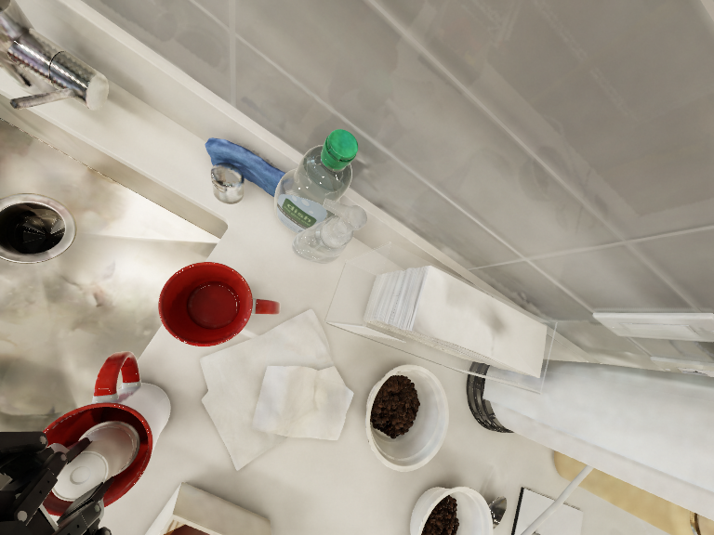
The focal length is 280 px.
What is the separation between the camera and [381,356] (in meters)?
0.486

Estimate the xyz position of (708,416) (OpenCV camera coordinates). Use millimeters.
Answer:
(355, 151, 282)

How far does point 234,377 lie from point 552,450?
689 mm

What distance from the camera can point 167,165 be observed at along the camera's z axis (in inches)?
15.62

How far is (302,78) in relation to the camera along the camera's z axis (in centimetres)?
26.2

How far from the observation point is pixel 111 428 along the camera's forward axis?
261 mm

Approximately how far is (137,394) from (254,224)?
0.255m

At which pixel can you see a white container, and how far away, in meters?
(427, 432), 0.463 meters

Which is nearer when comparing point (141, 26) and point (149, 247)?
point (141, 26)

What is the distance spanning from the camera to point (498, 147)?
9.39 inches

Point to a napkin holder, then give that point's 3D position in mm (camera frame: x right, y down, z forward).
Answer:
(353, 300), at (-4, 45, 380)

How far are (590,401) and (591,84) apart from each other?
0.383m

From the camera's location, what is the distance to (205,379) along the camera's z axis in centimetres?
37.4

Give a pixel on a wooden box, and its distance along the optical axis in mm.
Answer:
(181, 509), 311 mm

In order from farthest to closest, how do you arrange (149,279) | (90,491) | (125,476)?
(149,279), (125,476), (90,491)

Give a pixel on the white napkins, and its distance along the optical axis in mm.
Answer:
[245,403], 394 mm

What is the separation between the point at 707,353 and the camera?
375 mm

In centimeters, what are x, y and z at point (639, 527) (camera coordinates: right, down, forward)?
(70.2, 64.6, 69.5)

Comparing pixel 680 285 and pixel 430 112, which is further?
pixel 680 285

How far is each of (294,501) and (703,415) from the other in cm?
49.4

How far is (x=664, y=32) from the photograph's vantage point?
0.468 ft

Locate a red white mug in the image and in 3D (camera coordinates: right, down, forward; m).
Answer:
[218,301], at (-0.196, 0.048, 0.394)
